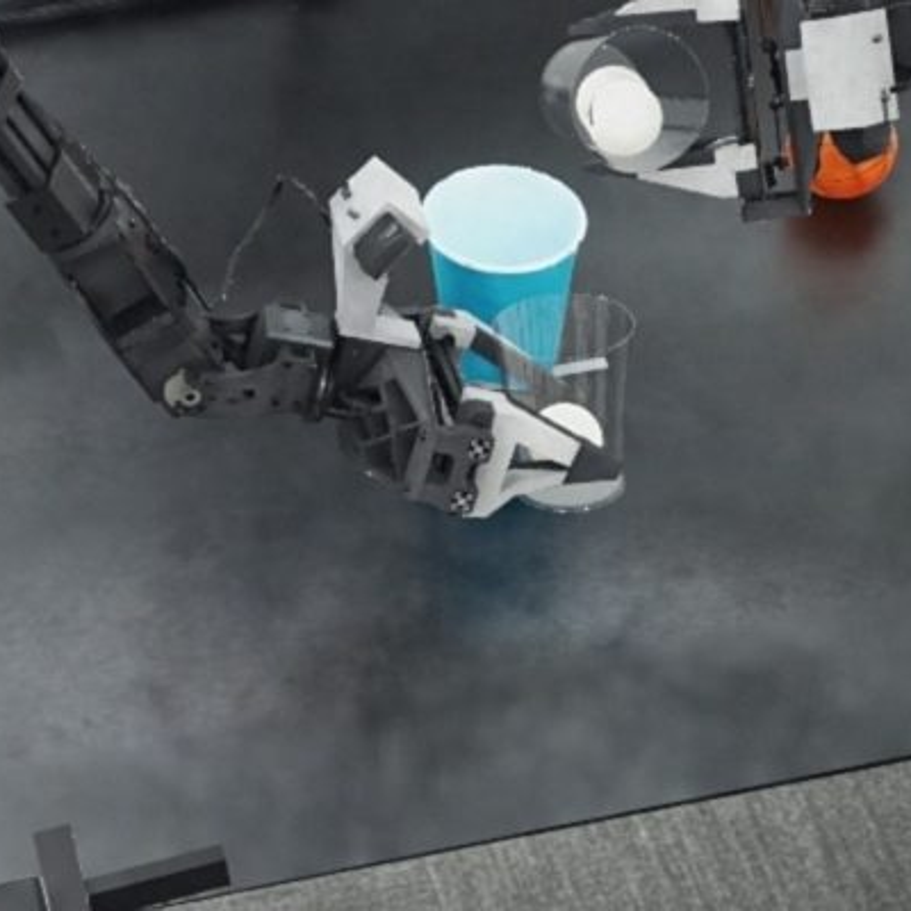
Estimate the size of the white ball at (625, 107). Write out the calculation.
Real span ≈ 3.9 cm
Edge pixels: (625, 80), (625, 154)
Span in pixels = 154 − 80 = 74 px
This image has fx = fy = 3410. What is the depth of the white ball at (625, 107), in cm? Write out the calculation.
Depth = focal length × real span / span in pixels = 3410 × 3.9 / 74 = 179.7 cm
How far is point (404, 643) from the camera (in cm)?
179.7
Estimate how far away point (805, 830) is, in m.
2.659
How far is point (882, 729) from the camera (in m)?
1.744
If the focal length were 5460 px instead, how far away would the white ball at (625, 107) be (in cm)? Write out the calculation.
Depth = focal length × real span / span in pixels = 5460 × 3.9 / 74 = 287.8 cm
